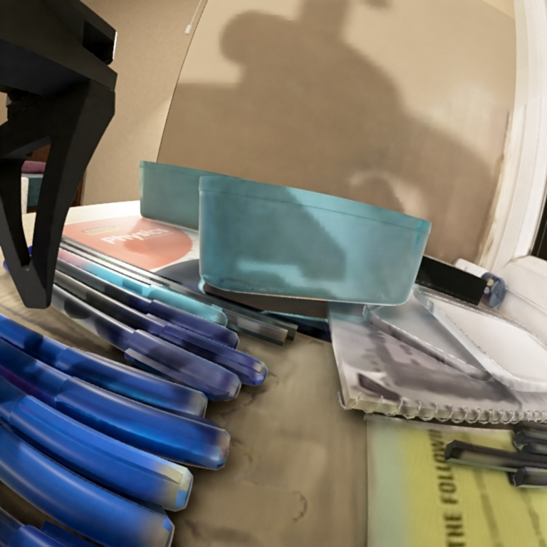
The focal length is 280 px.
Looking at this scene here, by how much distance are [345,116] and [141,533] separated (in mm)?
492

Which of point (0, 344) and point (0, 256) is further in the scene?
point (0, 256)

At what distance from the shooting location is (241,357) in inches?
3.64

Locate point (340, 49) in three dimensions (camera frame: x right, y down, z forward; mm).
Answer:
(114, -379, 362)

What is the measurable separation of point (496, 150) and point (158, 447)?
0.589m

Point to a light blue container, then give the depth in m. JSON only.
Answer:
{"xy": [325, 229], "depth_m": 0.137}

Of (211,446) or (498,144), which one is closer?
(211,446)

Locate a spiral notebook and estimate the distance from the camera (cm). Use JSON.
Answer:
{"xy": [418, 387], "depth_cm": 9.9}

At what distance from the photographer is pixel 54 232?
0.072 metres

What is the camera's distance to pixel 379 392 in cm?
9.2

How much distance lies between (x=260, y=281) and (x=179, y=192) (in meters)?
0.178

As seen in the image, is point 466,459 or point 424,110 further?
point 424,110

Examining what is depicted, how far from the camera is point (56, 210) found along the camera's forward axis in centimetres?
7.0

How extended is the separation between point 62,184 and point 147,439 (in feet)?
0.255

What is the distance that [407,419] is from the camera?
0.090 metres

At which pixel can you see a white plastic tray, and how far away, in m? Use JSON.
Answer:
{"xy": [507, 342], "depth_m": 0.163}

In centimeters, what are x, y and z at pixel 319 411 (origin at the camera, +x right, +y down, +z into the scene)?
(1.7, 5.0, 9.3)

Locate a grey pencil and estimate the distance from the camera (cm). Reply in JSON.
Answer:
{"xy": [251, 326], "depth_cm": 12.9}

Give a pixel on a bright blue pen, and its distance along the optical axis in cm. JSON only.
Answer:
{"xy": [115, 517], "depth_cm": 3.1}

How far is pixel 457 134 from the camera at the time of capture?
0.370m

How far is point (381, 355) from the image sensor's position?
0.119m

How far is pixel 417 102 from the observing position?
1.208 feet
